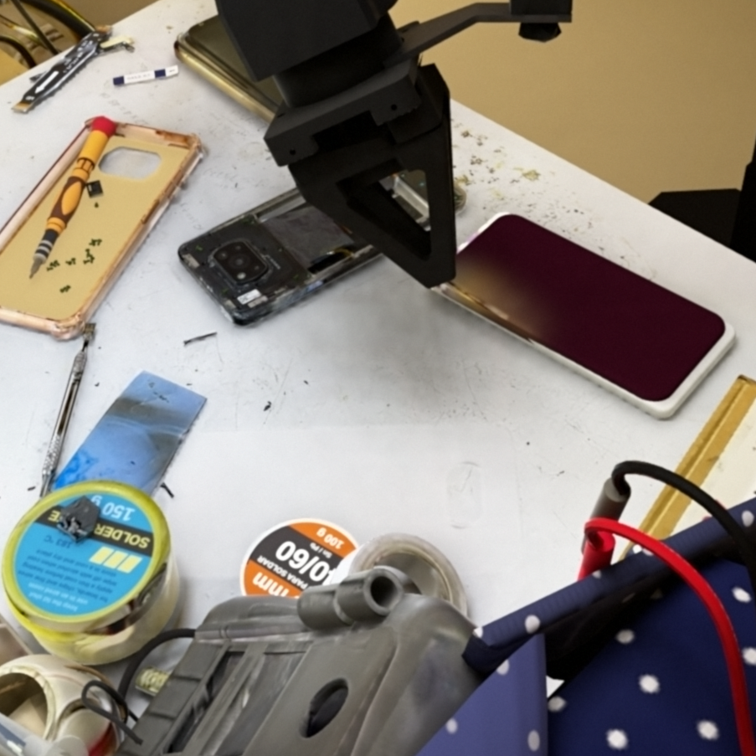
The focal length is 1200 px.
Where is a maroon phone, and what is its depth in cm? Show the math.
Location: (539, 290)
Opposite edges: (466, 240), (704, 375)
Apparent span = √((704 - 466)² + (375 - 240)²) = 274 px
True span ≈ 15.3 cm
Depth = focal length × true span / apparent span = 1200 × 15.3 / 274 = 67.0 cm
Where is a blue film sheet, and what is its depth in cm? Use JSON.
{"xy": [106, 451], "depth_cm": 61.3}
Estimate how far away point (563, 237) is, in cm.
68.6
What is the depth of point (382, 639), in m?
0.36
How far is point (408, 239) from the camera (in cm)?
56.0
